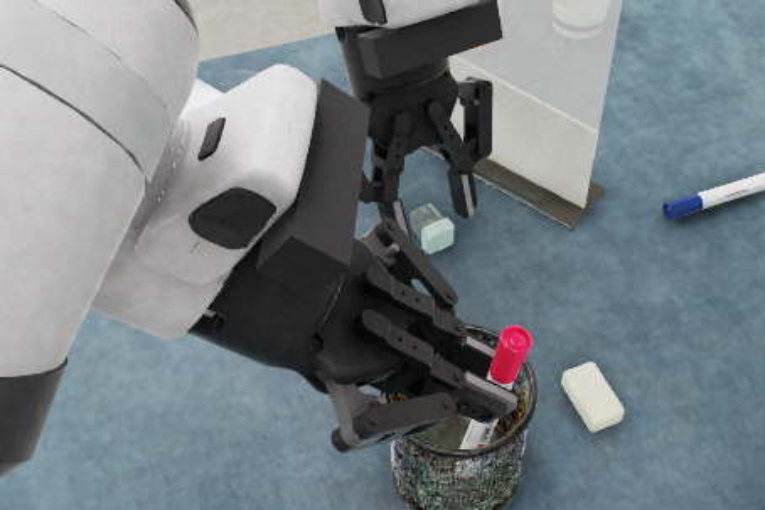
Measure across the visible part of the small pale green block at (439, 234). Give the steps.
Physical size ≈ 2.8 cm
Opposite edges: (421, 244), (453, 228)
Apparent size = sqrt((453 - 421)^2 + (244 - 228)^2) = 36 px
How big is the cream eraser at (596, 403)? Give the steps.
Physical size ≈ 4.6 cm
Opposite edges: (574, 367), (610, 425)
Apparent size = sqrt((610 - 574)^2 + (425 - 367)^2) = 68 px
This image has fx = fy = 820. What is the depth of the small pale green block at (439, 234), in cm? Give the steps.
Distance = focal length * physical size / apparent size = 820 * 2.8 / 36 = 63.8 cm
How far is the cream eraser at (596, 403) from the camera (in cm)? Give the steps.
Distance = focal length * physical size / apparent size = 820 * 4.6 / 68 = 55.5 cm
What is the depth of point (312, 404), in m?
0.57
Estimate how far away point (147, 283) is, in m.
0.32
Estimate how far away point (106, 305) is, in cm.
32.5
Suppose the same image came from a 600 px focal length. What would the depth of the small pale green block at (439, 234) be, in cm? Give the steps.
Distance = focal length * physical size / apparent size = 600 * 2.8 / 36 = 46.7 cm
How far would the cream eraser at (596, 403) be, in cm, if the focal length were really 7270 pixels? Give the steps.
Distance = focal length * physical size / apparent size = 7270 * 4.6 / 68 = 491.8 cm
